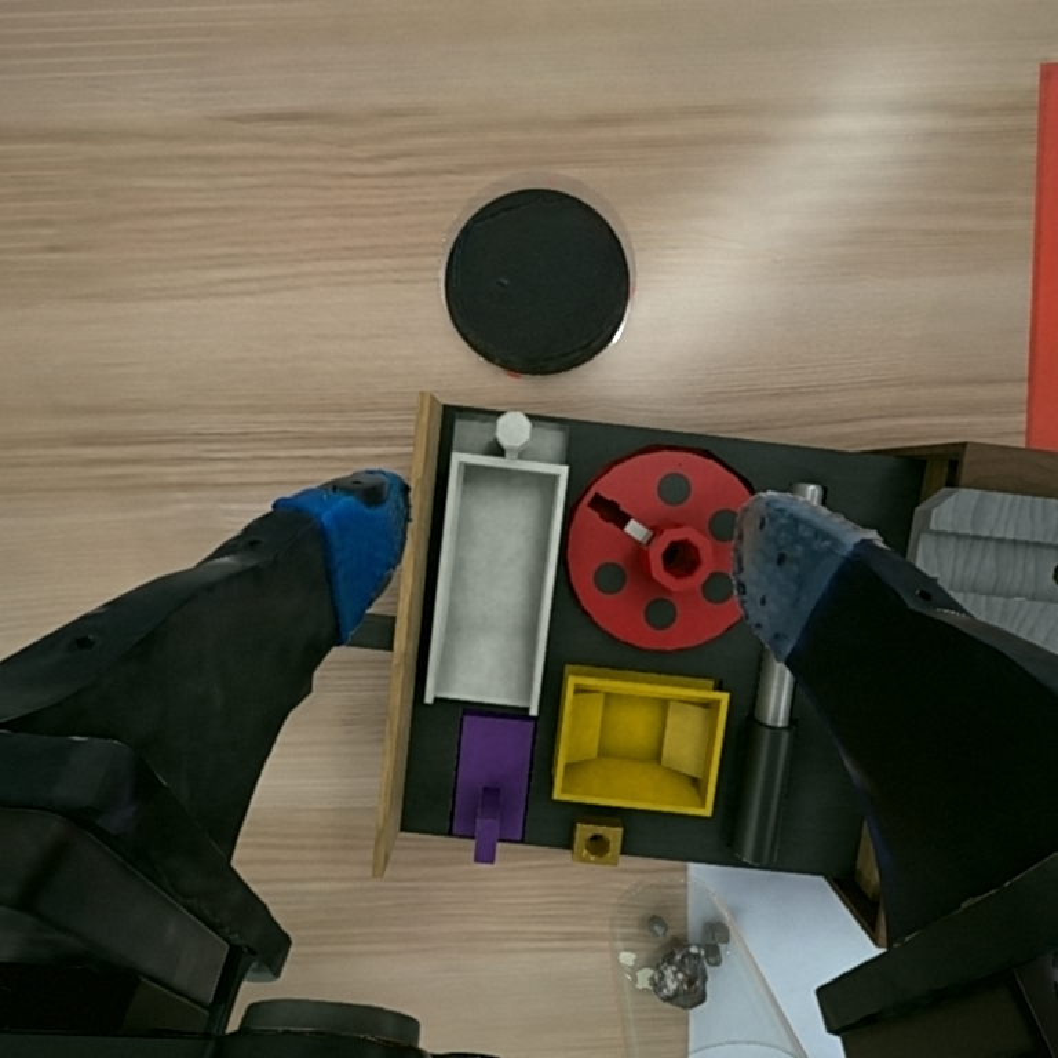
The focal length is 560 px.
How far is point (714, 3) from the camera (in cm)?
24.6
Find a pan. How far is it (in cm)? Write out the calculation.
Pixel: (492, 588)
Edge pixels: (482, 700), (515, 412)
Size in pixels = √((515 − 482)² + (700 − 412)²) = 290 px
Physical size ≈ 10.7 cm
Depth = focal length × physical size ÷ size in pixels = 560 × 10.7 ÷ 290 = 20.7 cm
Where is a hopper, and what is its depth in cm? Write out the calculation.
Pixel: (701, 732)
Edge pixels: (558, 730), (720, 748)
Size in pixels = √((720 − 558)² + (748 − 730)²) = 163 px
Physical size ≈ 6.1 cm
Depth = focal length × physical size ÷ size in pixels = 560 × 6.1 ÷ 163 = 21.0 cm
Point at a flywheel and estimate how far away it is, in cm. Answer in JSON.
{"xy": [701, 577], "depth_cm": 19.3}
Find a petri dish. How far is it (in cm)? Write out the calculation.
Pixel: (515, 251)
Edge pixels: (537, 170), (537, 382)
Size in pixels = 382 − 170 = 212 px
Physical size ≈ 9.1 cm
Depth = focal length × physical size ÷ size in pixels = 560 × 9.1 ÷ 212 = 24.0 cm
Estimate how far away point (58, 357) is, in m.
0.257
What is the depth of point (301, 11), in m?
0.245
